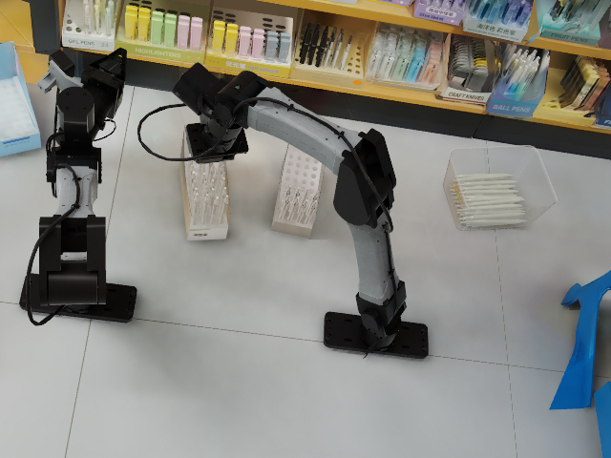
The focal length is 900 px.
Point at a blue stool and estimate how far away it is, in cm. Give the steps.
Position in the image: (571, 383)
Endpoints: (566, 409), (587, 283)
Size in pixels = sqrt((587 - 566)**2 + (409 - 283)**2) = 128 px
True size ~ 25.3 cm
Distance = focal length * true size / size in pixels = 900 * 25.3 / 128 = 177.9 cm
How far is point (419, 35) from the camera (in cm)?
192.2
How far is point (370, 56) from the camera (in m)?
1.843
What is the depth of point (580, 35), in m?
1.755
